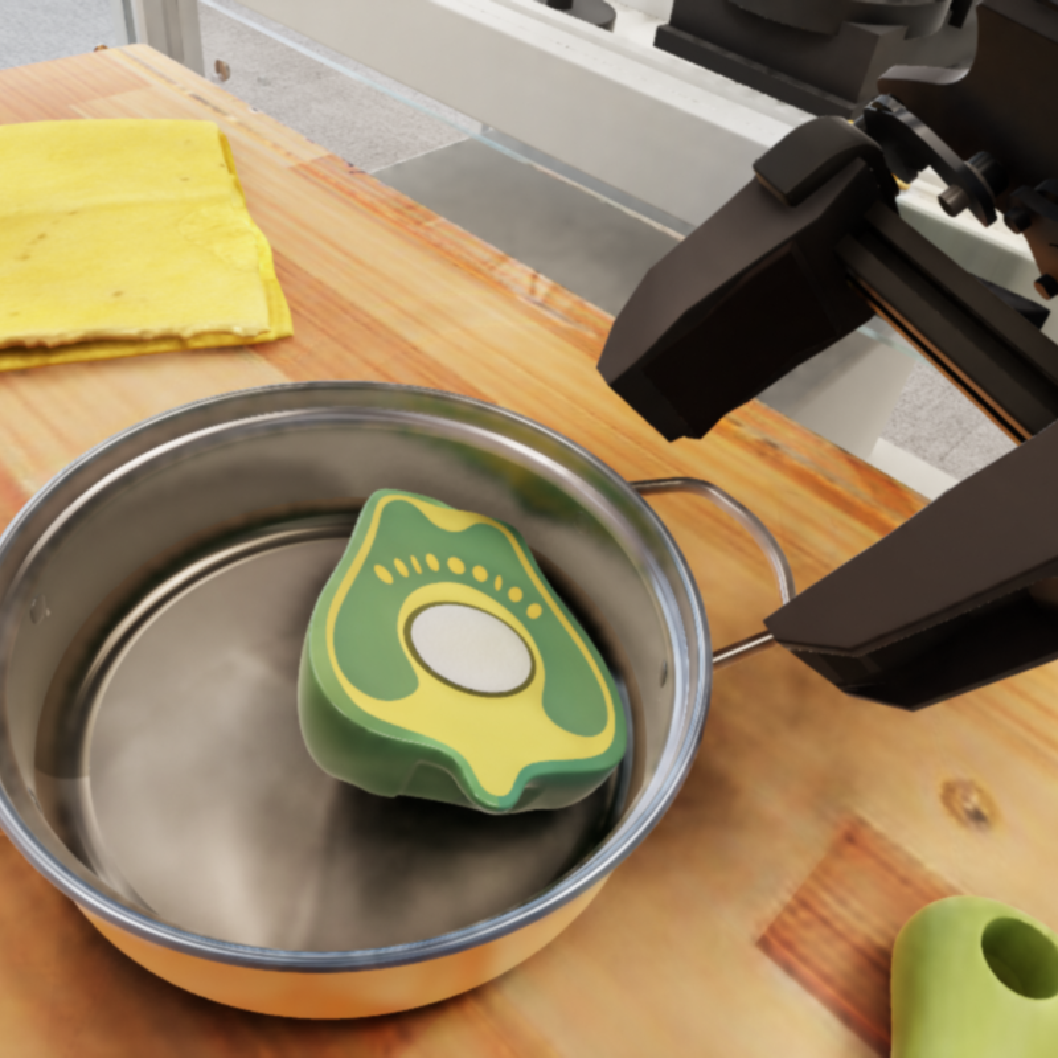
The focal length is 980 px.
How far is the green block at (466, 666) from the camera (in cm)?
14.3
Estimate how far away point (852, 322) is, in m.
0.164
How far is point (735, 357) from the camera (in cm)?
16.0
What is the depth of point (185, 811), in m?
0.142
